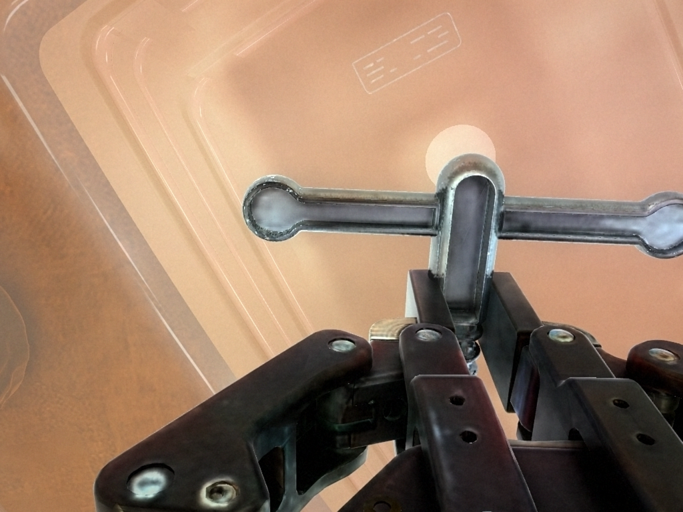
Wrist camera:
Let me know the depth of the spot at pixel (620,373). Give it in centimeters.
Its depth is about 12.2cm.

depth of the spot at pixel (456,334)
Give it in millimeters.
Close to 163mm.

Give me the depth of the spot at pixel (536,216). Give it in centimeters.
Estimated at 15.3cm.

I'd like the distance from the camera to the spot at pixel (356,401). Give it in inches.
Roughly 4.7in from the viewpoint.

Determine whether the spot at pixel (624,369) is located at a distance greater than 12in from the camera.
no

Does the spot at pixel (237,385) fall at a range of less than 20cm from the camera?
yes

